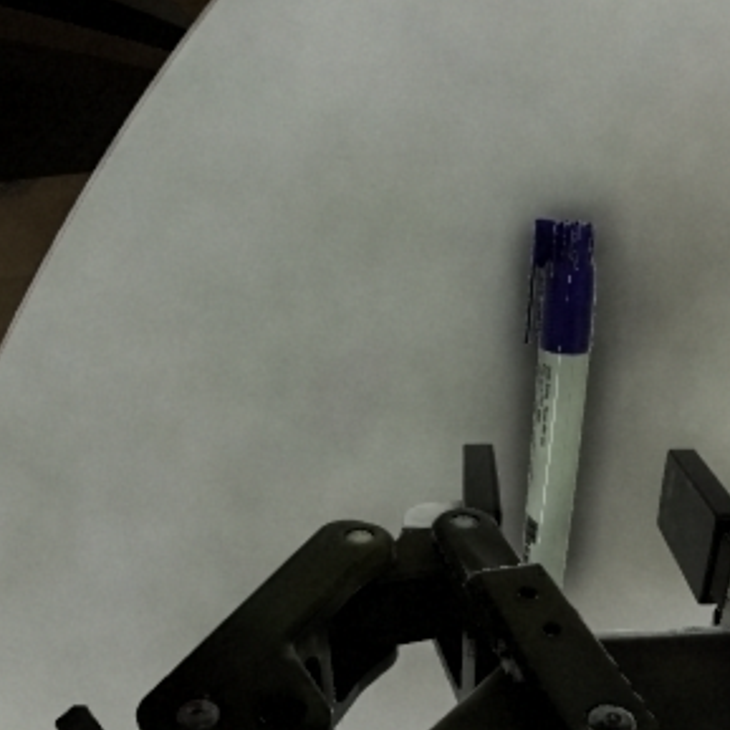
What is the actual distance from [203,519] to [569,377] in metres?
0.14

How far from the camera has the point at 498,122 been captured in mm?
196

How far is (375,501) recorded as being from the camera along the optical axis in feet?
0.77

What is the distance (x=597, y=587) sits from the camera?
0.23 metres

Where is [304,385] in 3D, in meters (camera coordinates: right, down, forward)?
(-0.019, 0.006, 0.226)

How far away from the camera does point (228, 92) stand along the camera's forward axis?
0.20 m

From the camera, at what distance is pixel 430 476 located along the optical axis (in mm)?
229

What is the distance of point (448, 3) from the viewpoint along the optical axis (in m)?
0.19

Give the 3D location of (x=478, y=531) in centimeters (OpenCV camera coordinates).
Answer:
(1.9, 2.8, 11.8)

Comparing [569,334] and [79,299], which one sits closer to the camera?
[569,334]

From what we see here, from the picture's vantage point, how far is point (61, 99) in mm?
372

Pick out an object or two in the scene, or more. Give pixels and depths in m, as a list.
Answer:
- white marker [562,407]: 0.200 m

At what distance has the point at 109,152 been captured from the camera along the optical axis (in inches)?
8.42

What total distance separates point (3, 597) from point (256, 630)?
240 mm

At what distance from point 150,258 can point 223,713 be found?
0.17 meters

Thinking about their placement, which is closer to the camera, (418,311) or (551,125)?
(551,125)

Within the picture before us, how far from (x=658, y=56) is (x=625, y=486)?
13.7 centimetres
